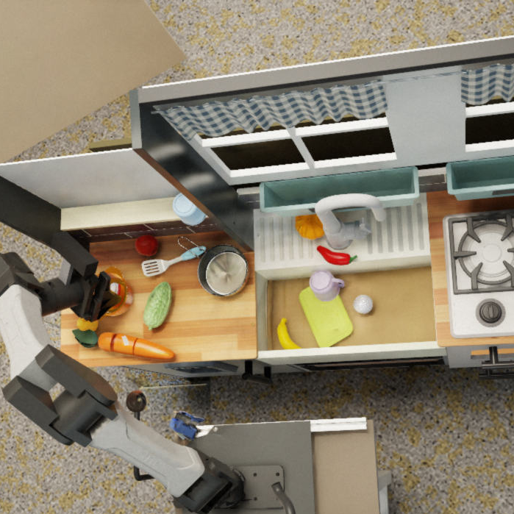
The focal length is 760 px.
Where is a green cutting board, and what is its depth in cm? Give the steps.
Location: (332, 326)
Edge pixels: (308, 321), (344, 305)
Apparent size = sqrt((344 - 308)**2 + (321 - 305)**2) = 39 px
Real size ~ 7.5 cm
Distance = focal length * real size / apparent size = 760 * 7.5 / 39 = 146.2 cm
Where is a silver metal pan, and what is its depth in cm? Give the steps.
Location: (216, 276)
Edge pixels: (197, 271), (238, 248)
Apparent size = sqrt((238 - 197)**2 + (271 - 248)**2) = 47 px
Real size ~ 8.7 cm
Distance = focal length * real size / apparent size = 760 * 8.7 / 47 = 140.7 cm
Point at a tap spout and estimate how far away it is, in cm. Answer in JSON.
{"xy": [326, 217], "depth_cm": 120.7}
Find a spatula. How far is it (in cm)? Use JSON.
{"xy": [163, 265], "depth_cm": 143.5}
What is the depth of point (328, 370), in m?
1.865
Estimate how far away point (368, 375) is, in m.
1.841
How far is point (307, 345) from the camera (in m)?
1.435
